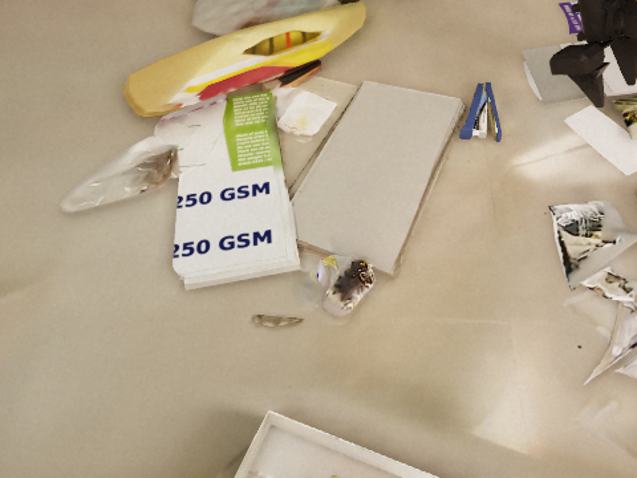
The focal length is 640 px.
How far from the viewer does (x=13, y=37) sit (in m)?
1.26

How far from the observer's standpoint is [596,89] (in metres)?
0.92

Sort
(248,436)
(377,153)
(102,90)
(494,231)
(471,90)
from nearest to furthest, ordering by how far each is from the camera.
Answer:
(248,436) → (494,231) → (377,153) → (471,90) → (102,90)

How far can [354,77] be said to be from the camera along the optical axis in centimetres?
110.7

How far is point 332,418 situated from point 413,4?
2.669 feet

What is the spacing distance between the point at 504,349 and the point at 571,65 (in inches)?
15.60

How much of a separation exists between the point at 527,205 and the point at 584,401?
290mm

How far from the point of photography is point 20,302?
2.901 ft

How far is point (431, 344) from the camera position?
805 millimetres

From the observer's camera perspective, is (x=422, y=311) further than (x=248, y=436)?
Yes

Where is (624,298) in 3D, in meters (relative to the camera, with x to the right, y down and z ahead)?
(0.379, 0.073, 0.813)

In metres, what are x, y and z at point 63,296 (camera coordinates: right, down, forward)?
(-0.360, 0.081, 0.884)

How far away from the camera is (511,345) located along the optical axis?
2.615 ft

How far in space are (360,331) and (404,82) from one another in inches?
18.68

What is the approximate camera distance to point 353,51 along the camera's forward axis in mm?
1149

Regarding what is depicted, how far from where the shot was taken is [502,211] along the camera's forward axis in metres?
0.92

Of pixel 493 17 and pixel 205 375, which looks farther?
pixel 493 17

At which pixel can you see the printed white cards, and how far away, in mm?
[227, 275], 868 mm

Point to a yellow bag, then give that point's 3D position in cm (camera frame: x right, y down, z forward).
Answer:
(288,40), at (-5.2, -34.2, 110.3)

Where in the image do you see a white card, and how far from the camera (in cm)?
[593, 120], 100.4 cm
